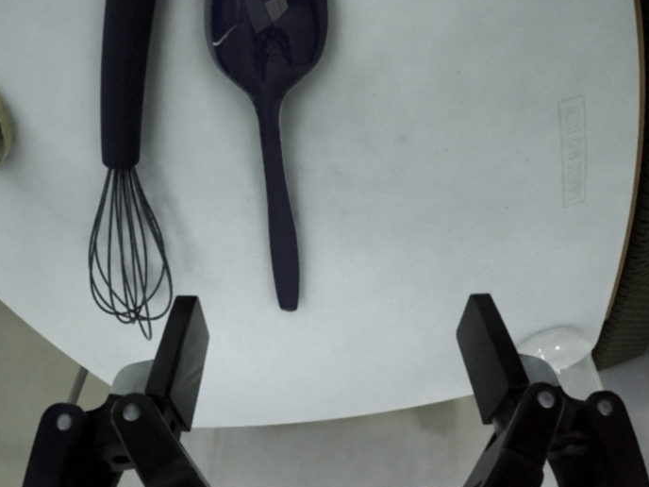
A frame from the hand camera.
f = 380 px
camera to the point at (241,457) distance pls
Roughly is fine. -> The point at (241,457) sits about 26 in away.
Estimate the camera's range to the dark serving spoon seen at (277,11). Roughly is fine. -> 5 in.
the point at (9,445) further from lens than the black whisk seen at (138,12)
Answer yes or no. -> Yes
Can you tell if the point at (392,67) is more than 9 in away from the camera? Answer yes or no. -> No
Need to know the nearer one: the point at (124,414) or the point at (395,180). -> Closer: the point at (124,414)
